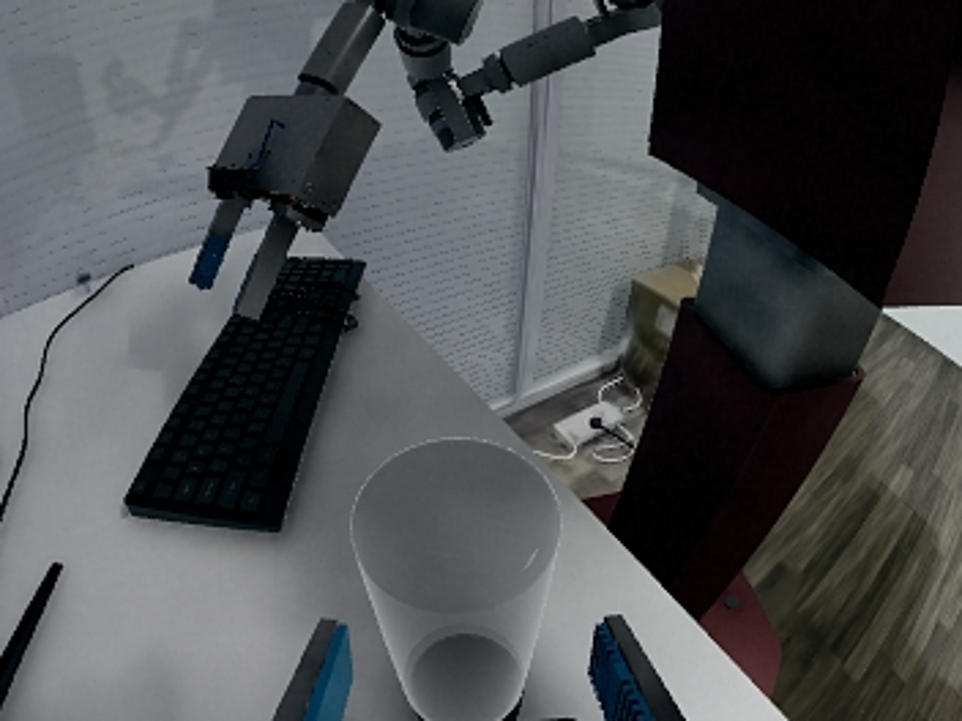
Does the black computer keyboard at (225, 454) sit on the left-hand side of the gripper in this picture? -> Yes
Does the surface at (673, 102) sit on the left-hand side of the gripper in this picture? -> No
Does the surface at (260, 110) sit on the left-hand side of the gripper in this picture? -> Yes
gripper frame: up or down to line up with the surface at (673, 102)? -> Up
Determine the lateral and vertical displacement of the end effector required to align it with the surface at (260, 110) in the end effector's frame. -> 16.8 cm to the left, then 28.4 cm up
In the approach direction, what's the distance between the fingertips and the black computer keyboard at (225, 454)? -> Approx. 25.2 cm
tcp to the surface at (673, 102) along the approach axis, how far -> Approx. 23.1 cm
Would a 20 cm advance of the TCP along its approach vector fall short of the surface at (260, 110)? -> Yes
